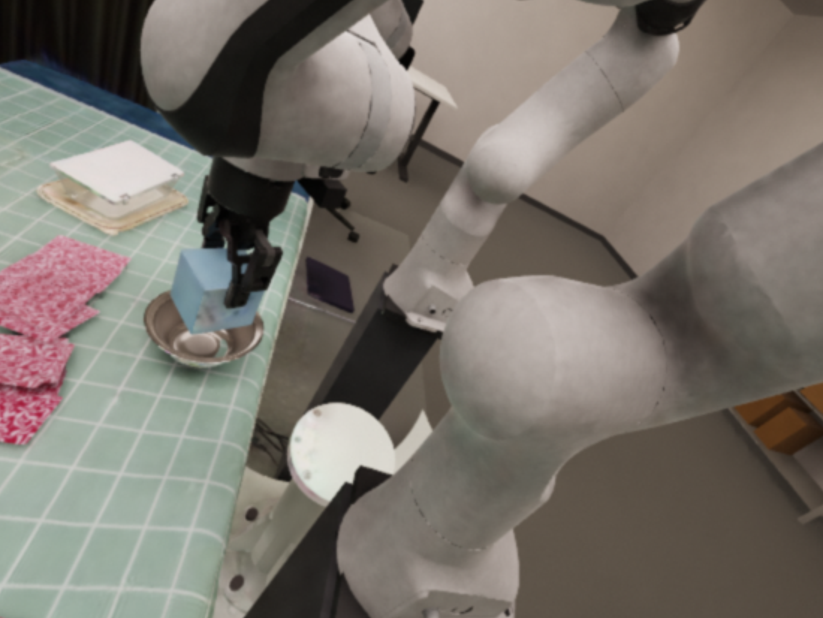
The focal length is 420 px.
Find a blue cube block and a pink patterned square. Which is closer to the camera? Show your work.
Blue cube block: at (204, 273), depth: about 45.1 cm
Pink patterned square: at (20, 419), depth: about 39.3 cm
Depths: 39.3 < 45.1
Closer to the camera: pink patterned square
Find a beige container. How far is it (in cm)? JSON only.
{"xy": [51, 192], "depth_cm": 61.5}
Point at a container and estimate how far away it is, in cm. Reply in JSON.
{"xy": [105, 187], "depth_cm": 60.4}
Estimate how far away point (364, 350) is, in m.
0.876
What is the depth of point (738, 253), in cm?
20.2
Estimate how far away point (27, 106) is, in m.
0.737
